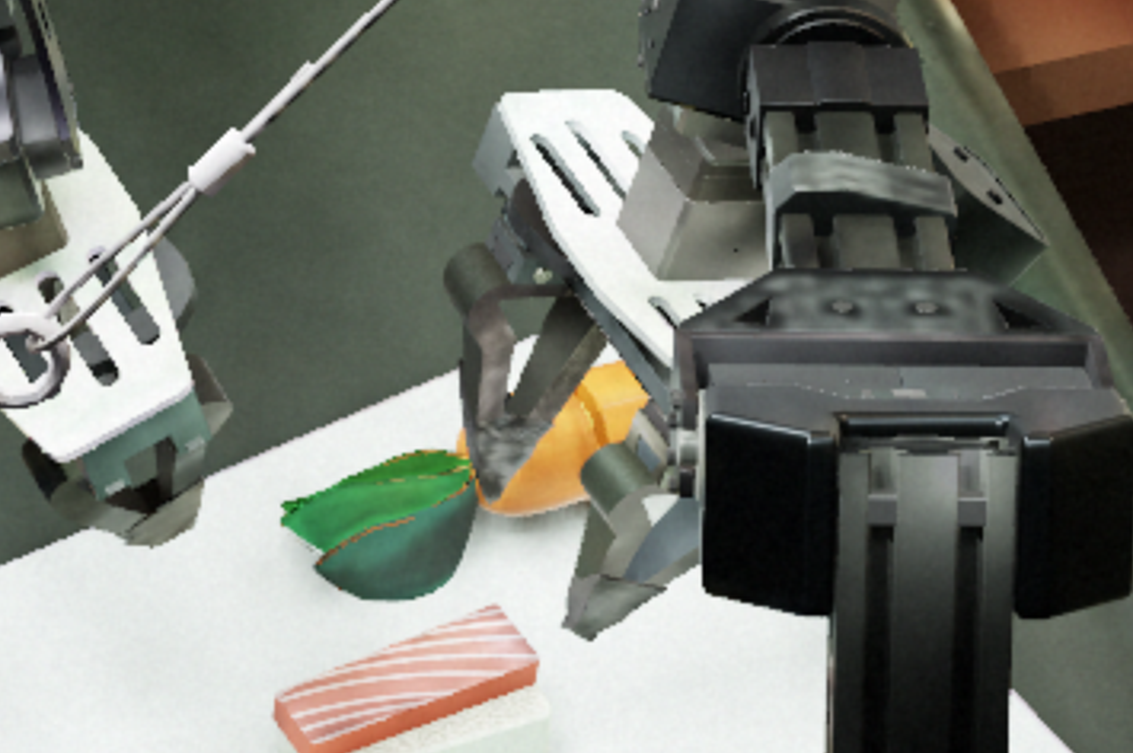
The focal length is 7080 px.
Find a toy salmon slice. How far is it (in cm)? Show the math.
Position in the image: (429, 687)
Edge pixels: (284, 735), (525, 639)
Size in pixels = √((525 - 284)² + (735 - 639)²) = 259 px
Physical size ≈ 7.8 cm
Depth = focal length × physical size / size in pixels = 7080 × 7.8 / 259 = 213.2 cm
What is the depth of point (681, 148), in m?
1.95
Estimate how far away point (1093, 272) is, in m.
2.24
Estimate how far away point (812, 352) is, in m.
1.67
